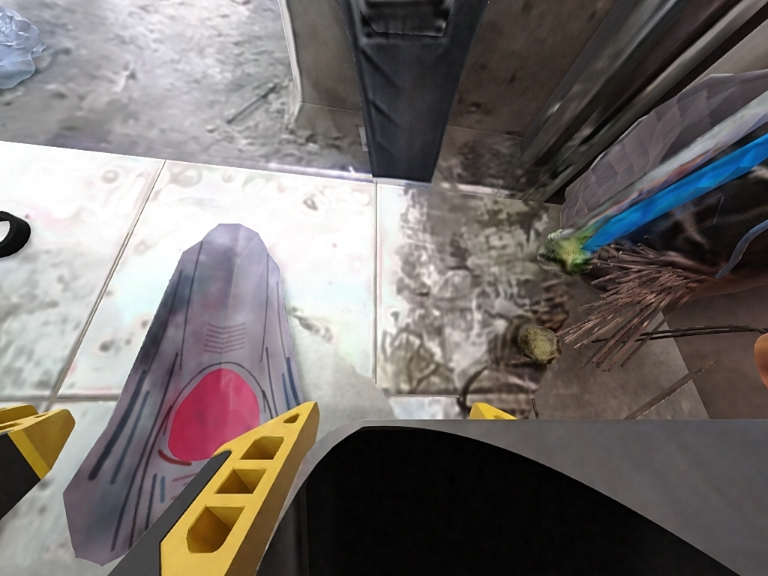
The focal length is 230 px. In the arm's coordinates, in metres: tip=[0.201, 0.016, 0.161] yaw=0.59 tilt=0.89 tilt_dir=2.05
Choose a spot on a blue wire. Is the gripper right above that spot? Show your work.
Blue wire: at (730, 263)
Going straight down, the gripper lands at: (365, 381)
Offset right in the image ≈ 0.403 m
Offset up in the image ≈ 0.131 m
Image right, in the arm's axes = (cos(yaw), sin(yaw)) = (cos(0.59), sin(0.59)) = (0.831, 0.556)
Image up, in the arm's axes = (-sin(yaw), cos(yaw)) = (-0.556, 0.831)
Move = offset right × image right + offset up × image up = 0.403 × (0.831, 0.556) + 0.131 × (-0.556, 0.831) = (0.262, 0.333) m
Target = tip + move = (0.201, 0.016) + (0.262, 0.333) = (0.463, 0.349) m
Distance to move = √(0.262² + 0.333²) = 0.424 m
Lined up (within 0.02 m)? 0.424 ≥ 0.02, so no
